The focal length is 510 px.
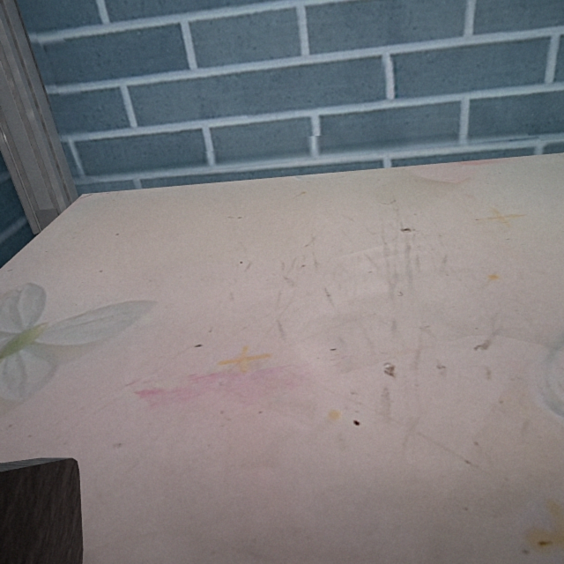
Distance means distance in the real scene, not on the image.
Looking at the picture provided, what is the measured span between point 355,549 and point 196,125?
0.37 metres

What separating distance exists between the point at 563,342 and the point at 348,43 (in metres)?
0.28

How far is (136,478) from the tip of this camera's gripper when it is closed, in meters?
0.14

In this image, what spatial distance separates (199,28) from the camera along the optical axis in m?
0.40

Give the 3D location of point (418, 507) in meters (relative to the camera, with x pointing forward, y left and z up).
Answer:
(0.156, -0.042, -0.069)

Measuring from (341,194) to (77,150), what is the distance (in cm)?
24.6

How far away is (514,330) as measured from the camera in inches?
8.82

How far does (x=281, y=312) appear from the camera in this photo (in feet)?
0.84

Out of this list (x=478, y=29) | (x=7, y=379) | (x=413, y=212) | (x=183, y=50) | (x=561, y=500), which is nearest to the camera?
(x=561, y=500)

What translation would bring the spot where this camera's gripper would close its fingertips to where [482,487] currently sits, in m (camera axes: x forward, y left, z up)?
(0.093, -0.043, -0.035)

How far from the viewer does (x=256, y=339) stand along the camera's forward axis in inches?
9.42

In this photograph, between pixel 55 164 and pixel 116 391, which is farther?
pixel 55 164

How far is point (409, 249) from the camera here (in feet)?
0.98

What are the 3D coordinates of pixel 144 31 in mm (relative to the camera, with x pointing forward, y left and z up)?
(402, 108, 198)

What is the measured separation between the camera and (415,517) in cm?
15.3

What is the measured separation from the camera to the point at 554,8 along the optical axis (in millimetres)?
368

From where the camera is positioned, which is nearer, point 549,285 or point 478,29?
point 549,285

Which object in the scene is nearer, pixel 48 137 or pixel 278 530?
pixel 278 530

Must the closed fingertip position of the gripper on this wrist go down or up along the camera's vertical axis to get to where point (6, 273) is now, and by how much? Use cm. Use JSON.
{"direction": "up", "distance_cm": 3.5}

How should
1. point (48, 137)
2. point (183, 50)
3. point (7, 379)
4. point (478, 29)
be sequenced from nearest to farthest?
point (7, 379) < point (478, 29) < point (183, 50) < point (48, 137)

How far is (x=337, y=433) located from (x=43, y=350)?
15.5 centimetres

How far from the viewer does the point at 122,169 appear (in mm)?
462

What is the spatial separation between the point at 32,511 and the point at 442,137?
0.42 metres

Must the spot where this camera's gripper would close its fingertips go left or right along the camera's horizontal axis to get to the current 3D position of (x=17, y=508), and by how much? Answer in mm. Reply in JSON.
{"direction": "left", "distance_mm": 47}

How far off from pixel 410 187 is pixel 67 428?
28.7cm

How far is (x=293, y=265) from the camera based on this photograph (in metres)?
0.30

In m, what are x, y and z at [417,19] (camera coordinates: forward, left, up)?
(0.379, -0.101, 0.196)
